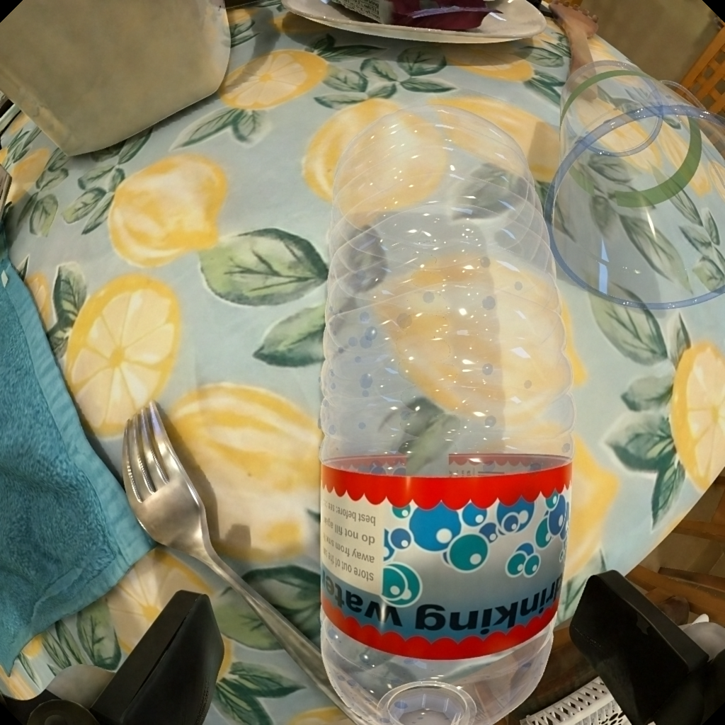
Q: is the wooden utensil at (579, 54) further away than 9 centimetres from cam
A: yes
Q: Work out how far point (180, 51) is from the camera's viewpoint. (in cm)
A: 11.4 centimetres
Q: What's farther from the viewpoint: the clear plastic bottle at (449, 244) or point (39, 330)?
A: point (39, 330)
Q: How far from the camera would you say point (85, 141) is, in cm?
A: 14.2 centimetres
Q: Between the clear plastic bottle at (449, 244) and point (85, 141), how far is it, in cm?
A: 25.3 centimetres
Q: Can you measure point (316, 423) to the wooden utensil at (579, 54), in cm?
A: 34.4 centimetres
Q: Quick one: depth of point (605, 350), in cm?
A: 12.1 centimetres
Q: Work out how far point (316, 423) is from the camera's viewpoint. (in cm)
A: 11.8 centimetres
